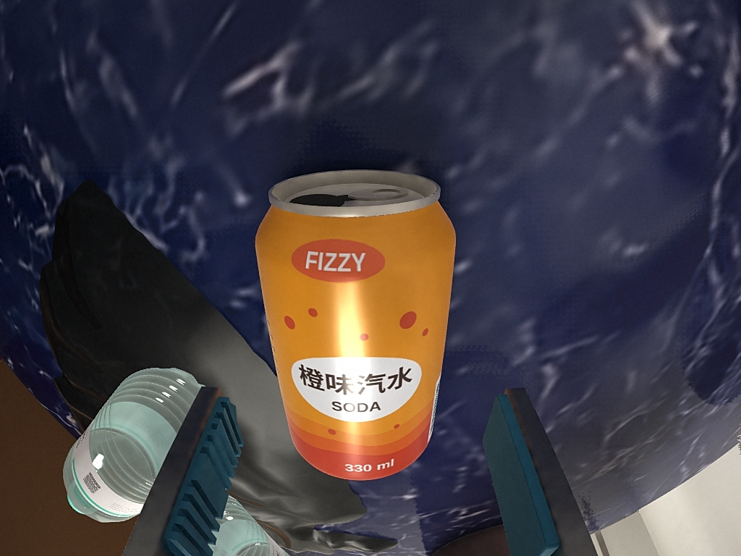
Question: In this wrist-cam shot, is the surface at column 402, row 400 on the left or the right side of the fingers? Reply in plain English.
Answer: The lateral correction needed for the surface at column 402, row 400 is to the right.

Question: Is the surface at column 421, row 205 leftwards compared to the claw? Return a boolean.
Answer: False

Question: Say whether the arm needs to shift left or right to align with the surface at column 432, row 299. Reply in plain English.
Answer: To bring the tool in line with the surface at column 432, row 299, nudge it right.

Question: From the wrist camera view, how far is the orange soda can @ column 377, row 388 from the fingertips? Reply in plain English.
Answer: From the end effector fingertips to the orange soda can @ column 377, row 388 it is 1.4 centimeters.

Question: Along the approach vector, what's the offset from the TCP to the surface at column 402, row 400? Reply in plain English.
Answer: Measured along the approach axis, the fingertips are short of the surface at column 402, row 400 by 1.6 centimeters.

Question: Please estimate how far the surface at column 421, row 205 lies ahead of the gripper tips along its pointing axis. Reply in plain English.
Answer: Along where the gripper points, the separation between its tips and the surface at column 421, row 205 is 2.7 centimeters.

